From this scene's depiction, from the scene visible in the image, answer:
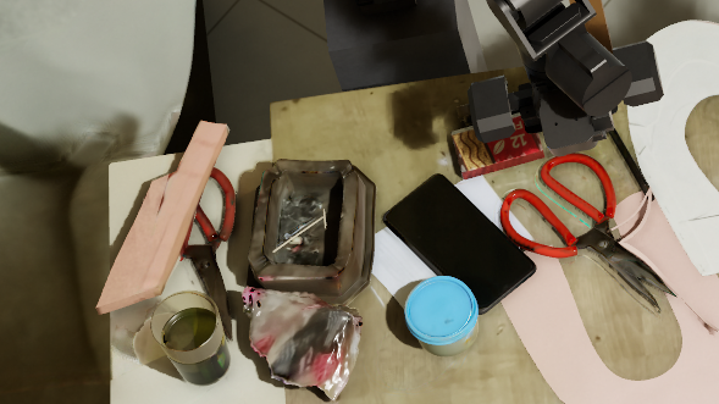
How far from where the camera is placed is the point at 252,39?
4491 mm

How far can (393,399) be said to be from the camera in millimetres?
3493

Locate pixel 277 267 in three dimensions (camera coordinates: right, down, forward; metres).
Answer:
(-0.082, 0.066, 3.535)

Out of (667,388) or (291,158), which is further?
(291,158)

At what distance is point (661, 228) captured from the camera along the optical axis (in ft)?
11.589

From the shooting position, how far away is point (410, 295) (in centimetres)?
349.4

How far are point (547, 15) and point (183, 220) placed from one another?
1.671 ft

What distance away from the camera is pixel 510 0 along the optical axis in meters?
3.250

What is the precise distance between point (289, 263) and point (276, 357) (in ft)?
0.378

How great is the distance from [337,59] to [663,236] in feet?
1.417

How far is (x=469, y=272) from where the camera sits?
3541 mm

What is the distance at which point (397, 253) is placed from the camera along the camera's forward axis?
3576 millimetres

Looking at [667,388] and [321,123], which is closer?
[667,388]

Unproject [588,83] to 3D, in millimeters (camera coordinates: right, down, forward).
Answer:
(213, -110, 3258)

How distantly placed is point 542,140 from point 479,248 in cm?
14.2

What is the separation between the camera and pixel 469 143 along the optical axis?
360.8 centimetres
